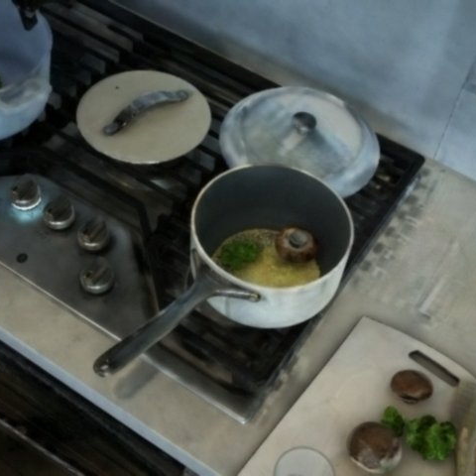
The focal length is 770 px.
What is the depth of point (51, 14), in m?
1.31
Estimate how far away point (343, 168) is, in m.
1.11
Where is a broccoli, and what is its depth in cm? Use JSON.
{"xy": [426, 442], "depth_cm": 90.6}
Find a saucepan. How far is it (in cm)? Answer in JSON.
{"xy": [218, 205], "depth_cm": 101.1}
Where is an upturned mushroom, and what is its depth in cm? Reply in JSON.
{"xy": [297, 239], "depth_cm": 100.4}
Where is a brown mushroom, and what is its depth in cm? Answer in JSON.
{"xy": [373, 451], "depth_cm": 87.8}
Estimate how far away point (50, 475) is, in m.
1.39
